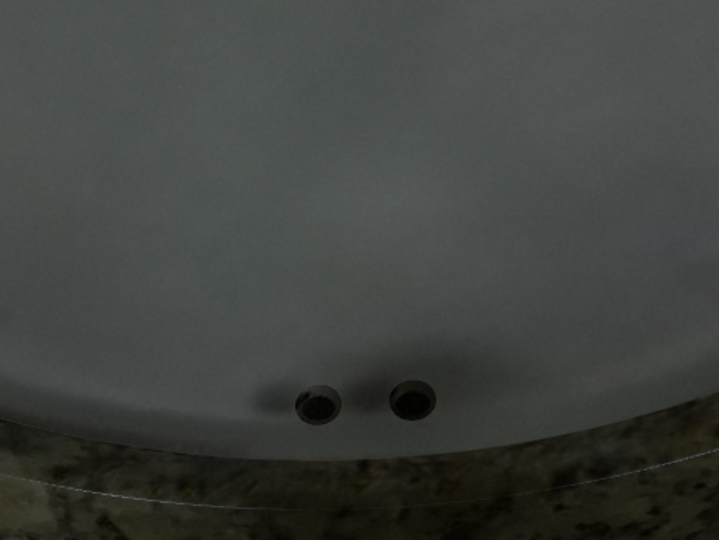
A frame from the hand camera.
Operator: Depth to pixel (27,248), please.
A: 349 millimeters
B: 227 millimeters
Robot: B: 227 millimeters
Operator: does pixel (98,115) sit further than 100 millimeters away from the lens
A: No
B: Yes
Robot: B: Yes
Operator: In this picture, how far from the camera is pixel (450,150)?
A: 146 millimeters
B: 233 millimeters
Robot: B: 233 millimeters
